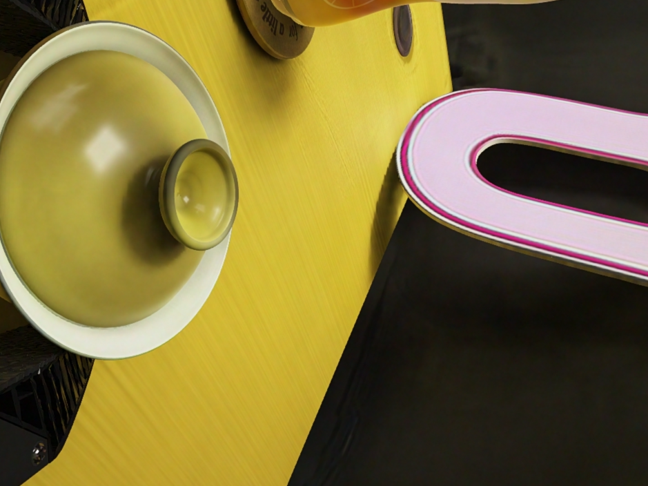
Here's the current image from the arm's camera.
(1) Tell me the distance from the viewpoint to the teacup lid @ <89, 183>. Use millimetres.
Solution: The teacup lid @ <89, 183> sits about 138 millimetres away.
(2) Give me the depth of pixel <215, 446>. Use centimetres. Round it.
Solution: 30 centimetres from the camera.
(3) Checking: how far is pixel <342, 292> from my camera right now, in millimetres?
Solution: I'd estimate 442 millimetres.
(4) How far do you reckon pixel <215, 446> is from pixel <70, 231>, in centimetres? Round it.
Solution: I get 20 centimetres.
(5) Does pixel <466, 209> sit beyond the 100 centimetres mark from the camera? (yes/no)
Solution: No.
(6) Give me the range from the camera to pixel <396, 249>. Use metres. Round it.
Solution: Somewhere near 0.62 metres.
